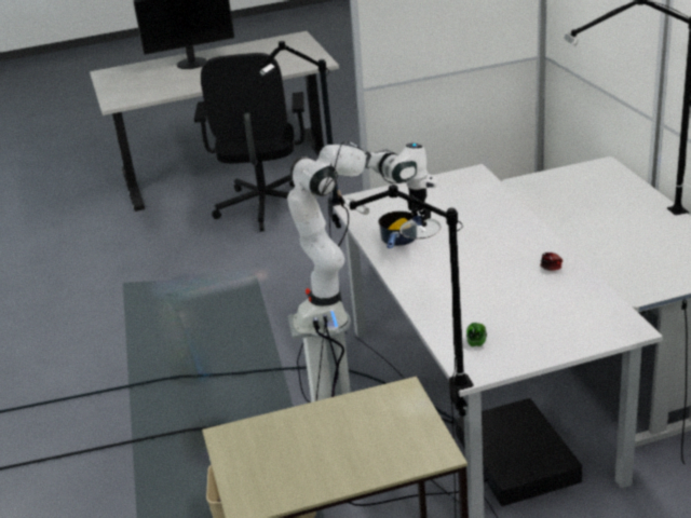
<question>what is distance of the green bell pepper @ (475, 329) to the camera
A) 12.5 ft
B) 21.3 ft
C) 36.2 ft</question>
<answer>A</answer>
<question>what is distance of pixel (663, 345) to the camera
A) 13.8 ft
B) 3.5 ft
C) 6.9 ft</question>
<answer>A</answer>
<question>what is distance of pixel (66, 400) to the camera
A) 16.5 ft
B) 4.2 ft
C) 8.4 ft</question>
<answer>A</answer>
